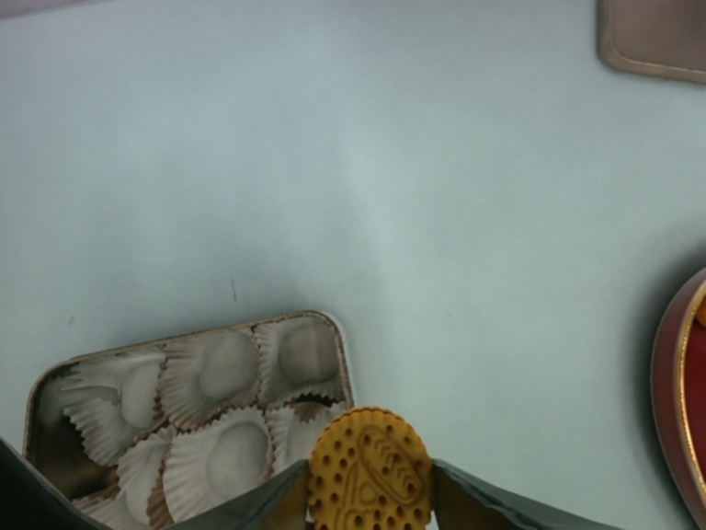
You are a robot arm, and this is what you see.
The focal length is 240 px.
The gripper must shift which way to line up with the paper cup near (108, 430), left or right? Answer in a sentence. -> Relative to the gripper, the paper cup near (108, 430) is on the left.
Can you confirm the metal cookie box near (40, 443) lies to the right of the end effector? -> No
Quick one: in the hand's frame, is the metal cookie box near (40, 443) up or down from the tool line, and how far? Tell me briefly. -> It's 0.040 m down in the gripper's frame.
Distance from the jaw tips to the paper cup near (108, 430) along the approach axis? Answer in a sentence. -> The approach-axis offset between the TCP and the paper cup near (108, 430) is 0.071 m.
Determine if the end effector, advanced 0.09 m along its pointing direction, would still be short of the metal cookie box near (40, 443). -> No
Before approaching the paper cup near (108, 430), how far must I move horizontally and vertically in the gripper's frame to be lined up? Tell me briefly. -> Go 0.185 m left and 0.062 m down.
